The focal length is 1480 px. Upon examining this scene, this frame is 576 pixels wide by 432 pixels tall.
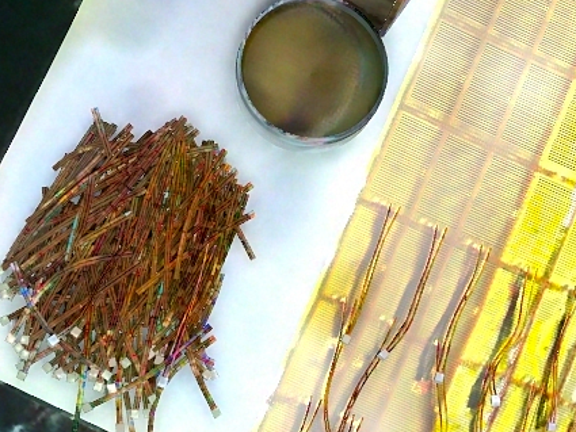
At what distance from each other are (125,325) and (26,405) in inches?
2.29

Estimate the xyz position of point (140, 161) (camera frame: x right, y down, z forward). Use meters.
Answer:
(-0.068, -0.025, 0.683)

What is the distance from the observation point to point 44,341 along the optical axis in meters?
0.680

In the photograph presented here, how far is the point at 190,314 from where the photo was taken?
676 mm

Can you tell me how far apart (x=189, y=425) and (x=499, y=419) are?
144 mm

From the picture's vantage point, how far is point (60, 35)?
0.703 m

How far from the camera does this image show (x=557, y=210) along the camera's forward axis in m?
0.710

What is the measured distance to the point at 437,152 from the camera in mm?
708

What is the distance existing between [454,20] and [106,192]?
7.42 inches

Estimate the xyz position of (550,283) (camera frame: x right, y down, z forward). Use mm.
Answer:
(125, 32, 704)

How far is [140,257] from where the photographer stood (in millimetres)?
674

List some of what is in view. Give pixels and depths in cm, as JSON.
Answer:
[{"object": "round tin", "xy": [306, 88], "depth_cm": 69.2}, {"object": "reddish-brown wire", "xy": [53, 340], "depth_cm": 66.0}]

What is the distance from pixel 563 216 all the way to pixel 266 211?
0.467ft

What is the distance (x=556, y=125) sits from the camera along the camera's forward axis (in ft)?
2.351

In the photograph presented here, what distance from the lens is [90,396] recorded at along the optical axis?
67.8cm
